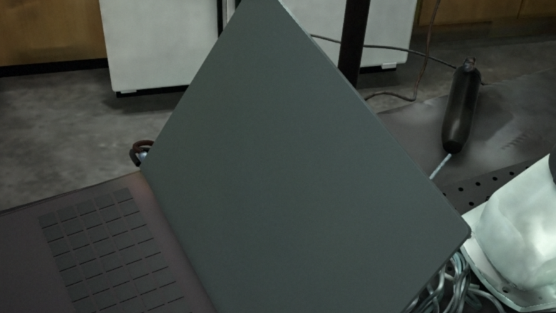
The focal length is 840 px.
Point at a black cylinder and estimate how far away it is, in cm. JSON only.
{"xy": [465, 92], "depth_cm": 113.3}
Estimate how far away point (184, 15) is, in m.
2.205
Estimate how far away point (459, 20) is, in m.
2.585
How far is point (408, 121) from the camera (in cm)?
114.6
